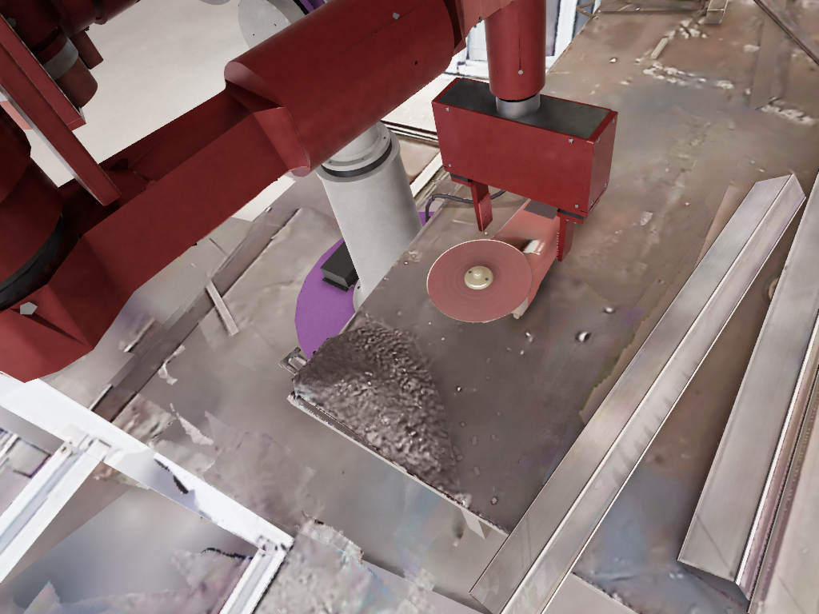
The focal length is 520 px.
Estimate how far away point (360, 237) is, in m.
1.007
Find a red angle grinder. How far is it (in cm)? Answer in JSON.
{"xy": [473, 288], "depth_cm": 51.9}
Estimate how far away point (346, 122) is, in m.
0.245
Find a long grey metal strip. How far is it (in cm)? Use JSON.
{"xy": [768, 210], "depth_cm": 56.5}
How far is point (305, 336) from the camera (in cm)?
124.7
